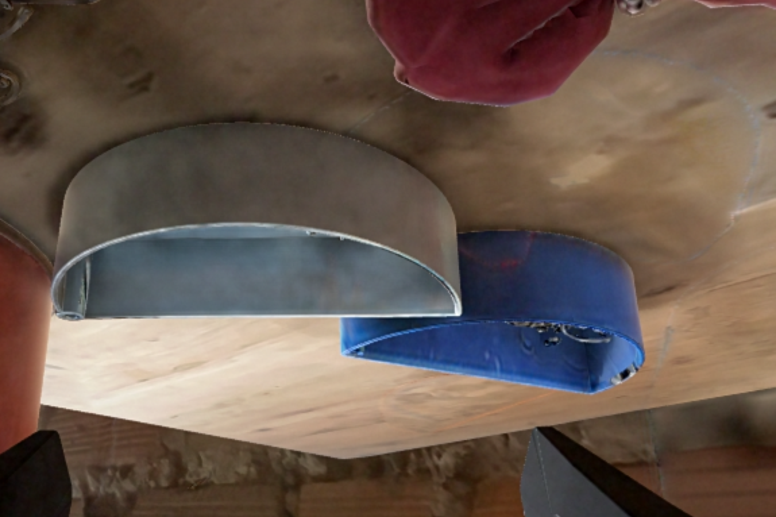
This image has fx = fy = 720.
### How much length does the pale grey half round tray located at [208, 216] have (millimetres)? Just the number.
86

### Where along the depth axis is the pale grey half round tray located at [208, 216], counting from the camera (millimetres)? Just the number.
133

